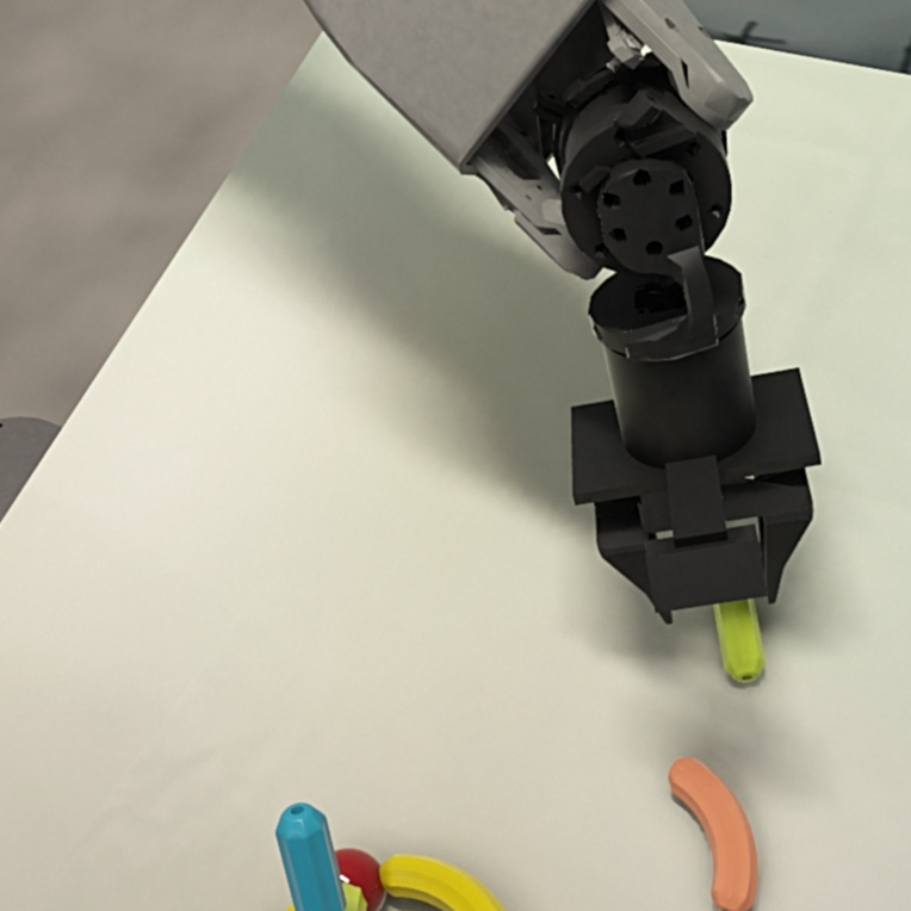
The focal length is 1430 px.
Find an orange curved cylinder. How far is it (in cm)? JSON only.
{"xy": [727, 825], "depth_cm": 62.9}
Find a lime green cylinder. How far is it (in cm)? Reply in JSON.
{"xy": [743, 631], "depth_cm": 67.2}
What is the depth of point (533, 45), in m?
0.502
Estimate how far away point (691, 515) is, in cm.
54.0
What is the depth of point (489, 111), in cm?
51.6
